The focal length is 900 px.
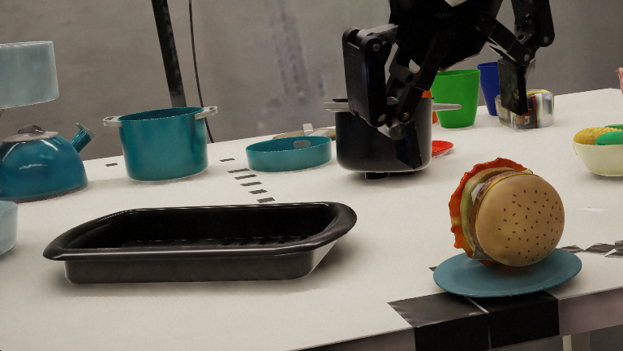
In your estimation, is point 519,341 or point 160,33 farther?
point 160,33

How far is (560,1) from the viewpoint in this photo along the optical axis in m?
1.852

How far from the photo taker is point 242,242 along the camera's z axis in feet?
2.602

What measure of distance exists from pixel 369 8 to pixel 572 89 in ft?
1.570

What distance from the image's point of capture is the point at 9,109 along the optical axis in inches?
63.62

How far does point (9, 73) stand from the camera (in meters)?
0.809

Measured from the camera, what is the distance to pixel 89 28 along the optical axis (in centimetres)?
163.1

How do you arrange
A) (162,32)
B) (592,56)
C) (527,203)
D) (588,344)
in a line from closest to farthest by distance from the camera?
(527,203)
(162,32)
(588,344)
(592,56)

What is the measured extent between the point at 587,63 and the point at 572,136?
80.5cm

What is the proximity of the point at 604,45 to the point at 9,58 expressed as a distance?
1428 millimetres

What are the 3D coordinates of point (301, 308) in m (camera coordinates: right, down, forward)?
(-0.007, 0.091, 0.617)

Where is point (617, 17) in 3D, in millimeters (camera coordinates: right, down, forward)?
(647, -333, 1905)

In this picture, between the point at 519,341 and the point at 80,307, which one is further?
the point at 80,307

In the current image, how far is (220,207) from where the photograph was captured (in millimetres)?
817

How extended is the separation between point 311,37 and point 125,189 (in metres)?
0.722

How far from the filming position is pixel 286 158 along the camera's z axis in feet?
3.656

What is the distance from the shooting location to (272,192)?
1.009m

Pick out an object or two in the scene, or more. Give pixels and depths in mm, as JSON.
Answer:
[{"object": "teal pot", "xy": [155, 136], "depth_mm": 1124}, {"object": "black roasting pan", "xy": [217, 230], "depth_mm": 820}, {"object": "small teal pan", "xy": [284, 154], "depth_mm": 1114}, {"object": "blue kettle", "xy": [45, 175], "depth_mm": 1099}, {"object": "toy burger", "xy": [494, 205], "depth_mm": 592}, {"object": "light blue appliance", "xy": [31, 72], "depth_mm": 823}]
